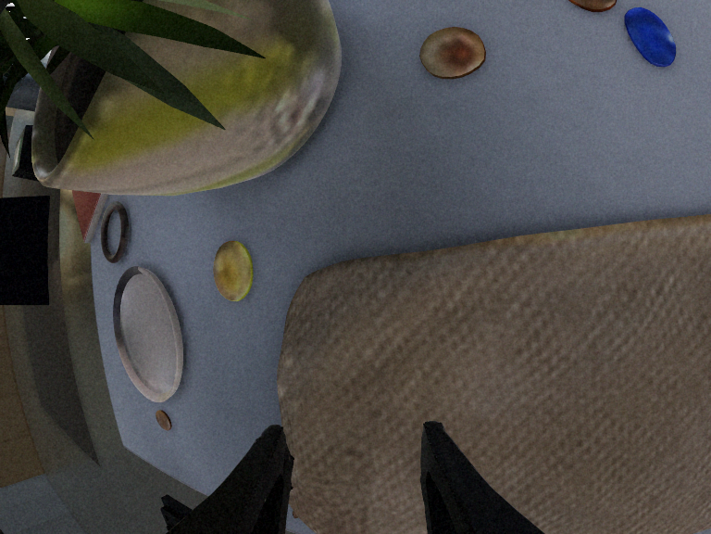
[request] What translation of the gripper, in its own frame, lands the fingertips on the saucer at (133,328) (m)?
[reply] left 0.239, then down 0.111, then forward 0.200
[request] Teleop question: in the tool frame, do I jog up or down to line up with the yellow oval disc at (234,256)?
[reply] down
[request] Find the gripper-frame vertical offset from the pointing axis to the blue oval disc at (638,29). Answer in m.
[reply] up 0.158
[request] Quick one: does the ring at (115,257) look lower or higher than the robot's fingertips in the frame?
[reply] higher
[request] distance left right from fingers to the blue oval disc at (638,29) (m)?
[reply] right 0.163
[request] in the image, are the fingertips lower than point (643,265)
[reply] yes
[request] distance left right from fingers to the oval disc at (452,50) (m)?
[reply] right 0.058
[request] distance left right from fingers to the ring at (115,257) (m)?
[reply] left 0.270
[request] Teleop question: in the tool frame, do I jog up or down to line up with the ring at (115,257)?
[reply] down
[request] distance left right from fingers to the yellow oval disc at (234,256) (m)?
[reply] left 0.087
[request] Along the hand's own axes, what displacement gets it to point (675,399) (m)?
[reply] right 0.164, then down 0.025, then forward 0.011
